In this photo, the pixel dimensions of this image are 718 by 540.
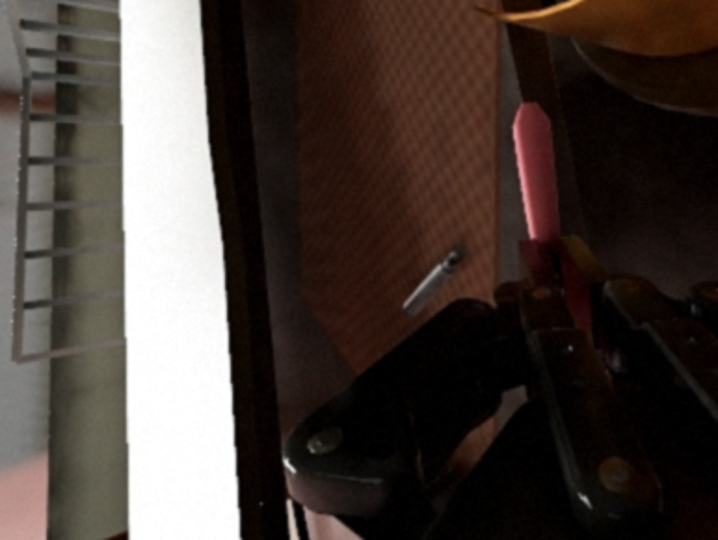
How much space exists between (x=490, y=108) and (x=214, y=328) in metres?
0.183

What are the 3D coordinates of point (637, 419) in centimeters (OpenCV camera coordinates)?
(4.9, 2.4, 8.3)

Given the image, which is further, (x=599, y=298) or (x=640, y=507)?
(x=599, y=298)

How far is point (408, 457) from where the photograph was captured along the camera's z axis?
83 mm

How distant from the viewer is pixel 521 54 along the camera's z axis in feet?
0.764

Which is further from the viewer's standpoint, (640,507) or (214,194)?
(214,194)

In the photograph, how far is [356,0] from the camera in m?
0.367

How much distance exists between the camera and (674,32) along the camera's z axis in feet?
0.607

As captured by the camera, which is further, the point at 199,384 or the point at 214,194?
the point at 199,384

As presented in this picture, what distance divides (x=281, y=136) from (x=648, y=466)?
561mm

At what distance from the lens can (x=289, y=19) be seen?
1.647 feet

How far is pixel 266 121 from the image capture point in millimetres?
616

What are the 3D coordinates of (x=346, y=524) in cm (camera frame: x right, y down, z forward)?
(0.0, 3.7, 8.6)

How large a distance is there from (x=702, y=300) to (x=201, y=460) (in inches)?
9.17

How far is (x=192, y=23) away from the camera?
233 millimetres

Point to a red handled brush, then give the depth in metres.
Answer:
(542,179), 0.157 metres

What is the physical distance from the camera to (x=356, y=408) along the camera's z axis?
0.095 meters

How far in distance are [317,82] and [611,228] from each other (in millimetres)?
360
